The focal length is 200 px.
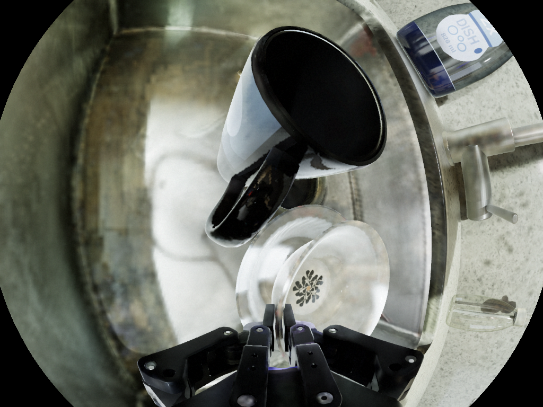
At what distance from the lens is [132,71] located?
6.55 inches

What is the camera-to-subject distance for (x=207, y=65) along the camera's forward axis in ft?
0.703

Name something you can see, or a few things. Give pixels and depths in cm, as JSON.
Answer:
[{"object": "clear bottle", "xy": [461, 313], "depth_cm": 15.9}, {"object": "black mug", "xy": [300, 71], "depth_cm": 11.6}, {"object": "tap mixer", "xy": [472, 212], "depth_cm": 17.5}]

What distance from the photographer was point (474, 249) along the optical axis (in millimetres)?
197

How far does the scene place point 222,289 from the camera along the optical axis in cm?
20.3

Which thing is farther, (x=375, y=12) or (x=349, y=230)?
(x=375, y=12)

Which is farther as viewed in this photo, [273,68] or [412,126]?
[412,126]

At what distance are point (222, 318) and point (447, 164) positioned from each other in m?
0.359

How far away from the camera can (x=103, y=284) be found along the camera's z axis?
14.1cm

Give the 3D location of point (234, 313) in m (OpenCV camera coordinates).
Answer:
(-0.044, 0.132, 0.205)

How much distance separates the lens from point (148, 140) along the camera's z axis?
17.9 cm

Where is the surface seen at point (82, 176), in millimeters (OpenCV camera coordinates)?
(-204, -29, 140)

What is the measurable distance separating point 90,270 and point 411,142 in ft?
1.356

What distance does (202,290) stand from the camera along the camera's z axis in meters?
0.193

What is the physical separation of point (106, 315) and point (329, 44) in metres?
0.313

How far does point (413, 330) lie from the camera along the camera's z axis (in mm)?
199

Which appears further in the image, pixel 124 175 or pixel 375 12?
pixel 375 12

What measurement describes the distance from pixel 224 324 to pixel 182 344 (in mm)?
146
